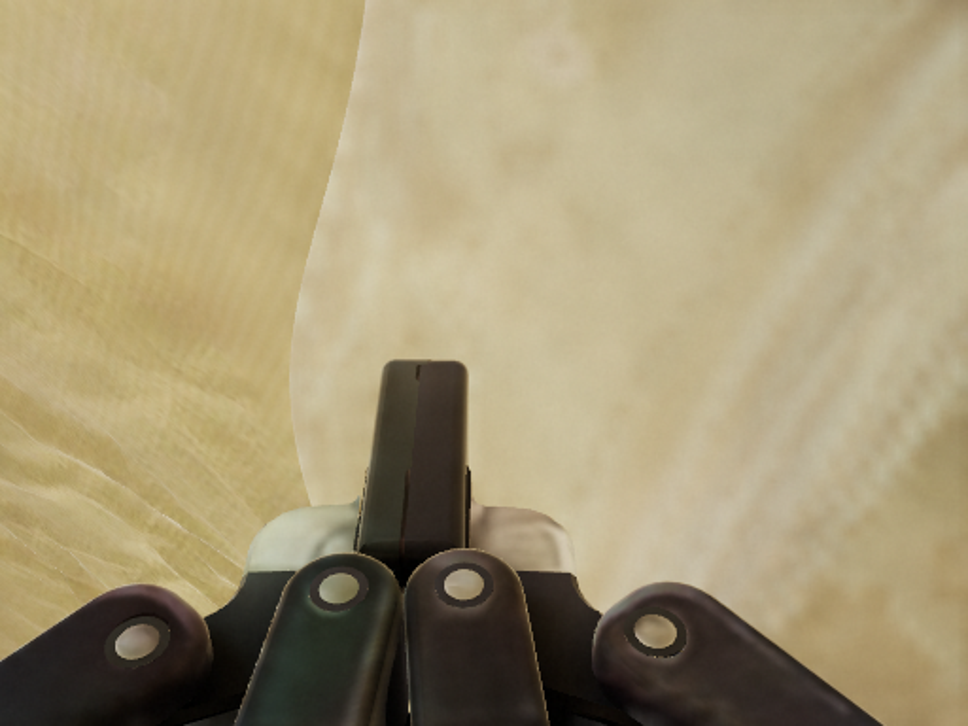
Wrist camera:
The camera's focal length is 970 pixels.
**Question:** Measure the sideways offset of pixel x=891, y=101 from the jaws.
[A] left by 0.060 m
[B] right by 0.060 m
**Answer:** B

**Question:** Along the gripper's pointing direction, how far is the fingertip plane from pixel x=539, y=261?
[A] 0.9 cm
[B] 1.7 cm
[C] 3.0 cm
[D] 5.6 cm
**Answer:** D

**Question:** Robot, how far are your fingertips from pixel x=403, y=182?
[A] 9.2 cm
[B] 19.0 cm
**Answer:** A

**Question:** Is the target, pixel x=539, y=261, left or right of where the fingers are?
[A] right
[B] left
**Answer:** A

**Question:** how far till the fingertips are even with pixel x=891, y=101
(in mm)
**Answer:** 10 mm

